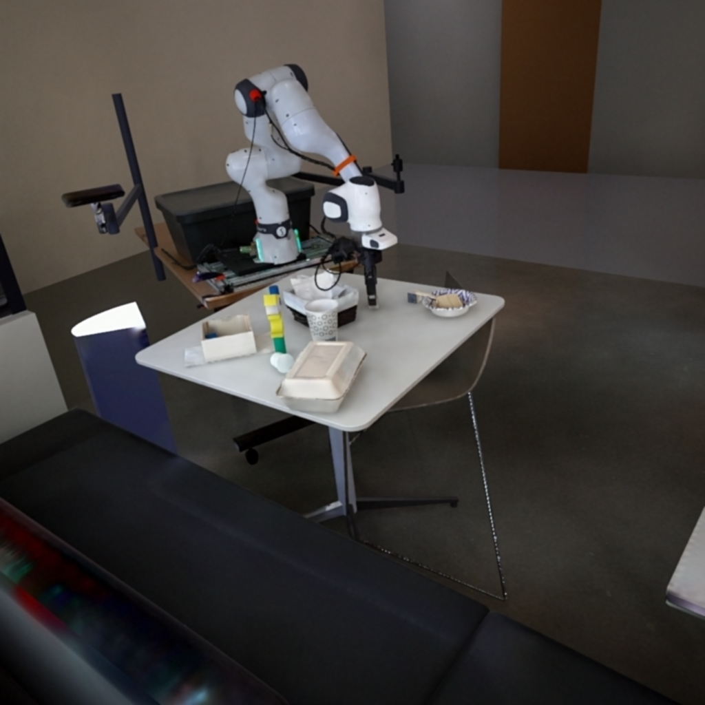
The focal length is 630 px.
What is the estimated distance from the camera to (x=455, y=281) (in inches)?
82.39

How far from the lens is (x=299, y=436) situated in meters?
2.574

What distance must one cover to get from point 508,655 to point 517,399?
1689 mm

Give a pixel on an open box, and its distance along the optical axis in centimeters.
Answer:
[224,346], 160.9 centimeters

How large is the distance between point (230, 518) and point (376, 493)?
839 mm

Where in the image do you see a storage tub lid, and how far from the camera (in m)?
(203, 197), 2.463 m

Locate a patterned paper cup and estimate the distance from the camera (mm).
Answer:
[315,310], 1631 mm

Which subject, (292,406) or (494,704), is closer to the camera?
(494,704)

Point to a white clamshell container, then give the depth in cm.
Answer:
[332,374], 132.9 cm

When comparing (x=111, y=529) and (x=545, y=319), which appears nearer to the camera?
(x=111, y=529)

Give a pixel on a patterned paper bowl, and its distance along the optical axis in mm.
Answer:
[441,311], 1715 mm

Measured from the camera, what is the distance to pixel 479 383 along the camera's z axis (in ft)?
9.267

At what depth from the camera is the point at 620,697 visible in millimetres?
992

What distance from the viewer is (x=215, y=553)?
1.369m

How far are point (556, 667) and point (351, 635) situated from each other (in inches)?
14.02

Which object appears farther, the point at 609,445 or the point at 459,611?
the point at 609,445

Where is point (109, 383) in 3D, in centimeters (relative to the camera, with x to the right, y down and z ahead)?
(-84.1, 10.8, 216.7)

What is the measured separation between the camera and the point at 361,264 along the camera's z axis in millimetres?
1753

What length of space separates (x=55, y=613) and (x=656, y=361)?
8.940 ft

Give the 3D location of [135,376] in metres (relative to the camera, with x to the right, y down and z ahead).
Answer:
(-0.751, 0.085, 2.173)

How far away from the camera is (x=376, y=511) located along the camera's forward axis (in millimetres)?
2131

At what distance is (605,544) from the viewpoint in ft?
6.275
